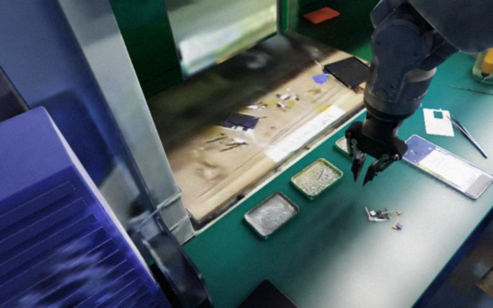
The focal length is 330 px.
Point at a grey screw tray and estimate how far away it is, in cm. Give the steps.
Location: (270, 223)
Endpoints: (252, 229), (290, 199)
Size in pixels = √((290 - 252)² + (229 - 199)²) = 48 px
Real size ≈ 9.2 cm
Distance = focal length × real size / size in pixels = 330 × 9.2 / 48 = 63.2 cm
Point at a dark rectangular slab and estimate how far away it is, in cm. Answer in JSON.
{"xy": [247, 123], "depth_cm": 72.7}
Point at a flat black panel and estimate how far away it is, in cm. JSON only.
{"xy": [349, 76], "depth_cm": 82.2}
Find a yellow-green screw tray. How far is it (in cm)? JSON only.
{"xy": [312, 187], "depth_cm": 63.9}
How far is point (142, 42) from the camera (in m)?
1.153
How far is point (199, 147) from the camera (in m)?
0.692
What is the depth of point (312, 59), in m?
0.900
